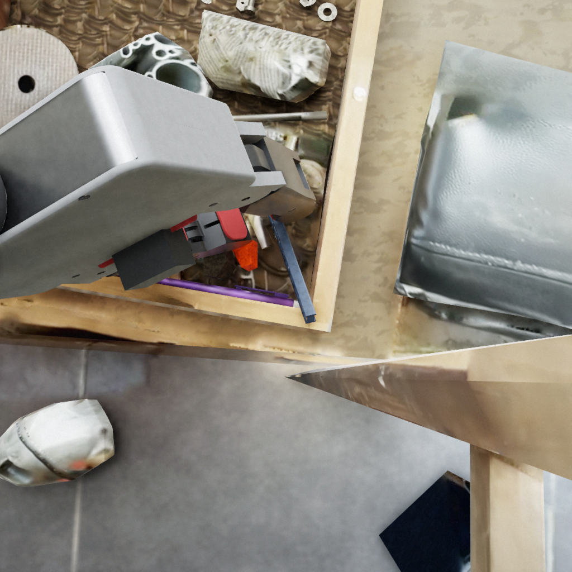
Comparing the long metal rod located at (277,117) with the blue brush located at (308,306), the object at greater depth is the long metal rod.
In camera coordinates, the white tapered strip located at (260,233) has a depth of 0.587m.
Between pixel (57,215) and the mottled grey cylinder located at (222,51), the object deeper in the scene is the mottled grey cylinder located at (222,51).
